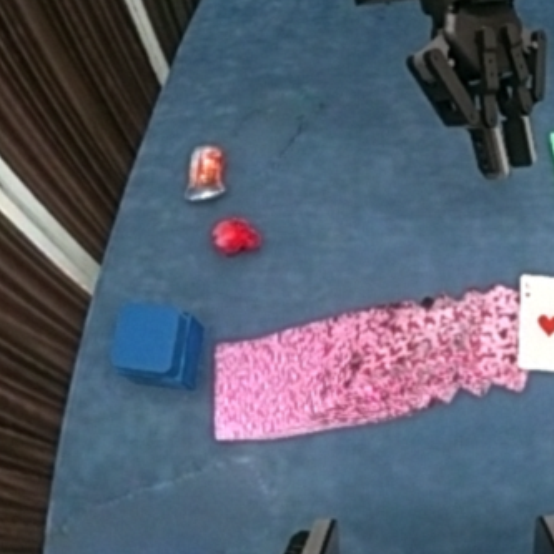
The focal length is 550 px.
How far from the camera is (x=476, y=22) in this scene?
12.62 inches

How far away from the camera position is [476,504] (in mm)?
390

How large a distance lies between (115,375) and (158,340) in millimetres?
89

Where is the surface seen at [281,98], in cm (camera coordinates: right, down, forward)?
(0.2, -20.1, 60.5)

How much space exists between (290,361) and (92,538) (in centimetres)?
24.8

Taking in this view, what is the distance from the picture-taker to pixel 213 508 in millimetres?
438

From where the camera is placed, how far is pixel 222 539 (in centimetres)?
42.5

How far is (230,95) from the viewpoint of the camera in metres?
0.62

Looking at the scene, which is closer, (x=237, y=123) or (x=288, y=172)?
(x=288, y=172)

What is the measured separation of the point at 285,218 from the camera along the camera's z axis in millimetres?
537

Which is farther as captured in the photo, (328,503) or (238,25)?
(238,25)

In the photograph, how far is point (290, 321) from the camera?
0.49 m

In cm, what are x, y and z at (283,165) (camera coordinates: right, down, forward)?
(0.6, -11.5, 56.4)

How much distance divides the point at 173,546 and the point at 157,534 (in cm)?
1.7

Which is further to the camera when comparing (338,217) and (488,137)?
(338,217)

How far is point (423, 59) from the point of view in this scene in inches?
12.28

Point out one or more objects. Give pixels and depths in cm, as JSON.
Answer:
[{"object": "blue block", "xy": [155, 333], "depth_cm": 45.5}]

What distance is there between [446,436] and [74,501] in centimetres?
33.5
